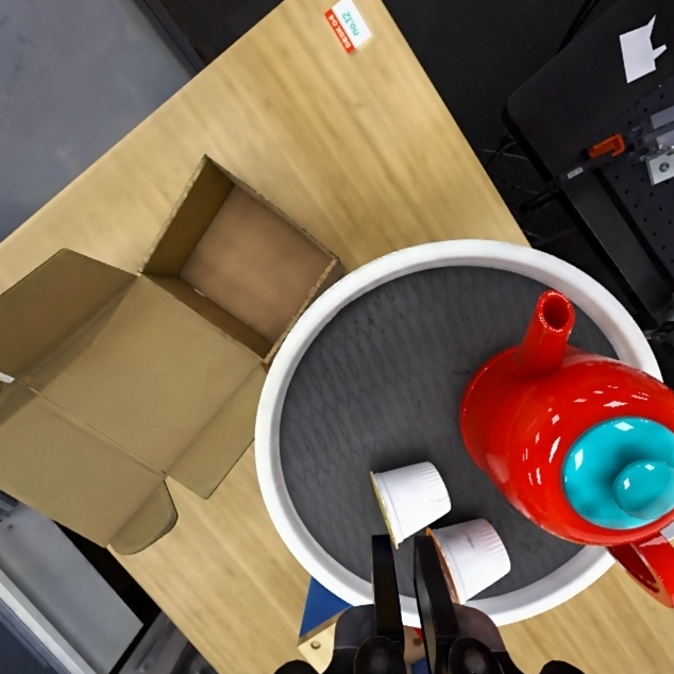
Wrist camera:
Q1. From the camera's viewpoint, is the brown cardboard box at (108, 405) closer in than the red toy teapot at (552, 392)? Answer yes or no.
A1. no

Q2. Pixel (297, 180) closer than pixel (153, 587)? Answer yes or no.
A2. yes

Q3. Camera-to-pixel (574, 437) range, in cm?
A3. Depth: 12.2cm.

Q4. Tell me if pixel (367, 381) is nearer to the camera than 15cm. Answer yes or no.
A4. no

